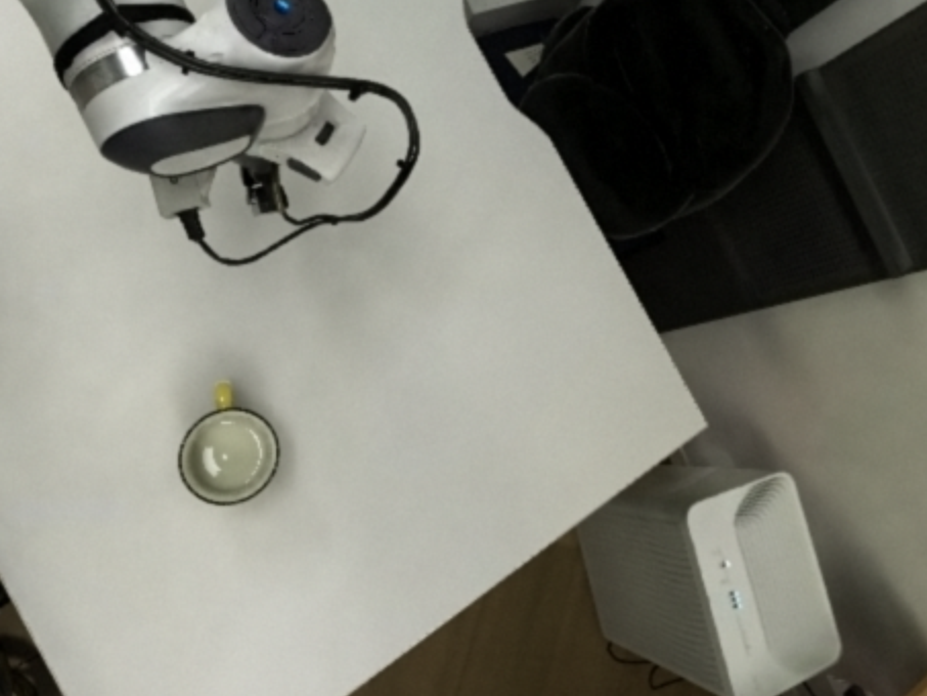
### In this image, is the yellow cup at (242, 461) narrower than 20 cm?
Yes.

### Which one is closer to the lens, the rucksack at (696, 103) or the white rounded box at (657, 563), in this image?
The rucksack is closer.

### How much distance lies between the yellow cup at (242, 461) and the rucksack at (696, 103), point to point in cm?
About 72.7 cm, straight-line.

### From this vantage point, how far off is the yellow cup at (242, 461) in cm?
Looks like 85.3 cm.

